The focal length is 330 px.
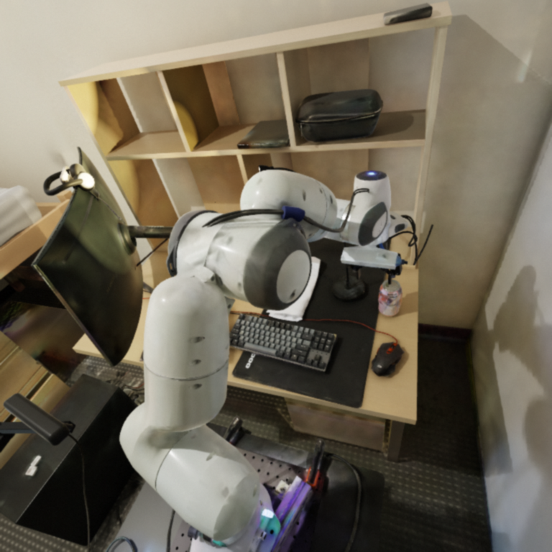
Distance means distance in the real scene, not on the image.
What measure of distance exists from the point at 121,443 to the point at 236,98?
1.230 m

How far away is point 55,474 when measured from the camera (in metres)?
1.251

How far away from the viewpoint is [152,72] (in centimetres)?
132.1

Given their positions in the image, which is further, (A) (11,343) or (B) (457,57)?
(A) (11,343)

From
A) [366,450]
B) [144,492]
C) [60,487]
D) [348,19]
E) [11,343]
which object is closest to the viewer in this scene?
[144,492]

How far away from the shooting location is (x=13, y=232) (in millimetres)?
1631

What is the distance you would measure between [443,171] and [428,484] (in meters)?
1.282

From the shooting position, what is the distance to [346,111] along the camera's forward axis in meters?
0.941

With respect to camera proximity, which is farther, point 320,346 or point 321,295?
point 321,295

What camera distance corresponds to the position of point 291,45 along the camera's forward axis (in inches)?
33.91

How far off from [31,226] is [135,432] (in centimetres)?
170.2

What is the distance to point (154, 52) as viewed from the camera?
4.144 feet

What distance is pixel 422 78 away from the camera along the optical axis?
3.500ft

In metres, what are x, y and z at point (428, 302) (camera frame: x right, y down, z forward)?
(0.788, 0.135, 1.703)

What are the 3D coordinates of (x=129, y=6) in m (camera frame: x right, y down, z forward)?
(-0.523, -0.964, 1.180)

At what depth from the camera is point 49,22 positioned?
130.8 centimetres

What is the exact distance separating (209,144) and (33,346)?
5.303 feet
